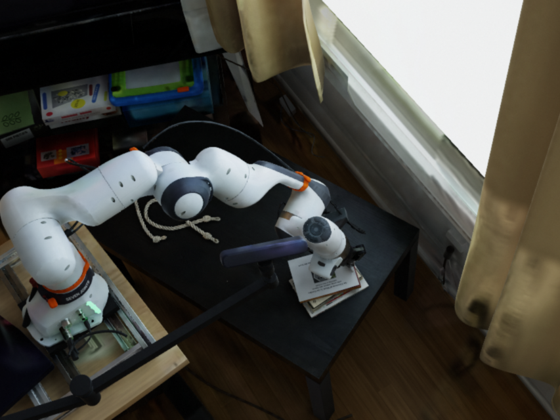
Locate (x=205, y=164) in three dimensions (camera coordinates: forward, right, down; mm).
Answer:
(1968, -172, -105)

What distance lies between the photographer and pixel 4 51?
2.918m

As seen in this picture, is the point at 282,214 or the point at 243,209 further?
the point at 243,209

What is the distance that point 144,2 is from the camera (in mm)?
2835

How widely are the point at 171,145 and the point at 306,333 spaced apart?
0.799 metres

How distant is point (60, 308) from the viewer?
6.792 ft

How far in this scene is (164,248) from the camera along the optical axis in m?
2.610

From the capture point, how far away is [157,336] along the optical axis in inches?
85.32

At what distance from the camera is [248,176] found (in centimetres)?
202.3

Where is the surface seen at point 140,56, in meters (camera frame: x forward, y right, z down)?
(2.872, -0.470, -0.515)

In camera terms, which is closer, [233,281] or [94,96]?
[233,281]

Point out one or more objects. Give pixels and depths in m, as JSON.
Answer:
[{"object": "cream rope", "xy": [205, 219], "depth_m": 2.630}]

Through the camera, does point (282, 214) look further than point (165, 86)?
No

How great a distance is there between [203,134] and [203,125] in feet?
0.111

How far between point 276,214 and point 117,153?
0.881m

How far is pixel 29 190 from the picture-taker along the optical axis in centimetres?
190.4

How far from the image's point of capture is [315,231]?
2.125 m

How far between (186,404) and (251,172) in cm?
103.8
